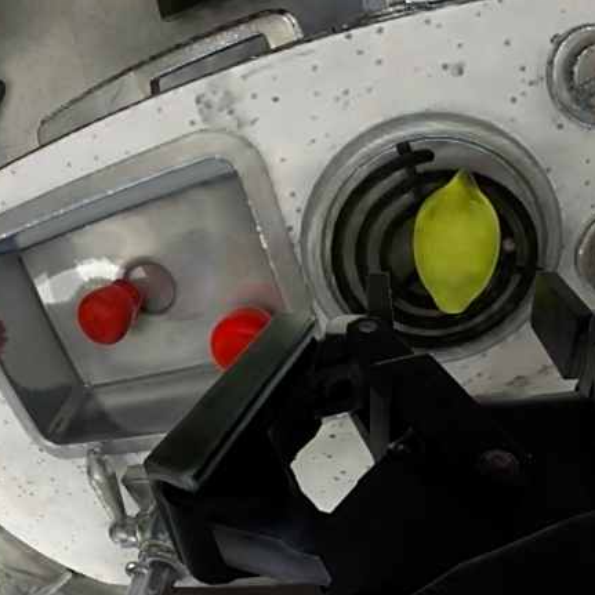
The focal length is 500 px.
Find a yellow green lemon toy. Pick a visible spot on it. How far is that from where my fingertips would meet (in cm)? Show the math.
Where the fingertips would meet: pixel (461, 289), depth ~ 17.0 cm
Yellow green lemon toy: pixel (441, 222), depth ~ 20.0 cm
Forward = object depth - fingertip depth = 20.0 - 17.0 = 3.0 cm
Right of the fingertips ~ -0.1 cm
Down from the fingertips ~ -2.6 cm
Straight-line distance = sqrt(forward**2 + right**2 + down**2) = sqrt(3.0**2 + (-0.1)**2 + (-2.6)**2) = 4.0 cm
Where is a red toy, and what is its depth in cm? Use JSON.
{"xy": [112, 304], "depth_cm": 30.7}
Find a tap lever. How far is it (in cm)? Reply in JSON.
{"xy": [100, 483], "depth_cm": 29.1}
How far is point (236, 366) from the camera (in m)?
0.100
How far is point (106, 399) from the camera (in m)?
0.363
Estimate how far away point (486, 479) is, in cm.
6.8
